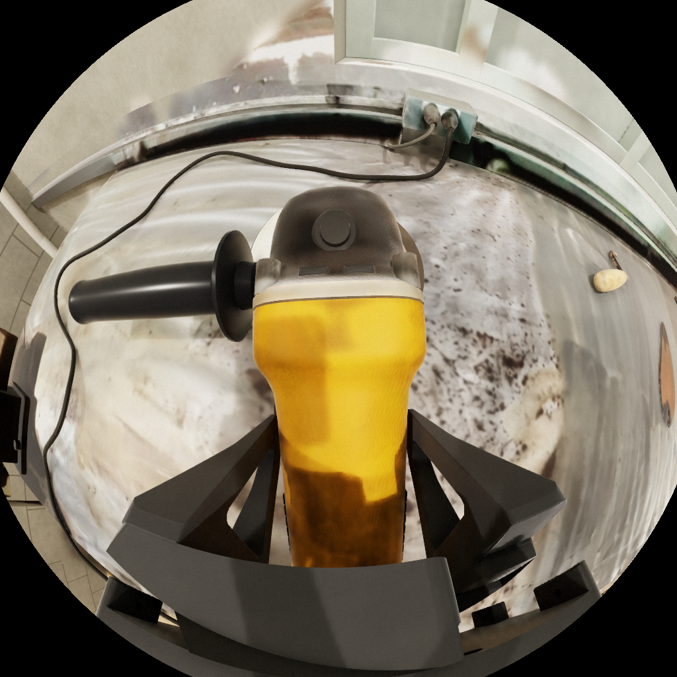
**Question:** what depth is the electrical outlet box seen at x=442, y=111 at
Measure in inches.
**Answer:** 8.5 inches

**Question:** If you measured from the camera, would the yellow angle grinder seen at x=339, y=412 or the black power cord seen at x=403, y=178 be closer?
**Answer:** the yellow angle grinder

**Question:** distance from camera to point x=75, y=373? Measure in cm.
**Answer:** 19.6 centimetres

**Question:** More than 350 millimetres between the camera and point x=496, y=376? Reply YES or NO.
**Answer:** NO

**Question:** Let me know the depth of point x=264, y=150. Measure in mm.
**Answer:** 315 millimetres

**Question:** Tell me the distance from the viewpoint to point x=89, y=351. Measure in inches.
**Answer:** 8.1 inches

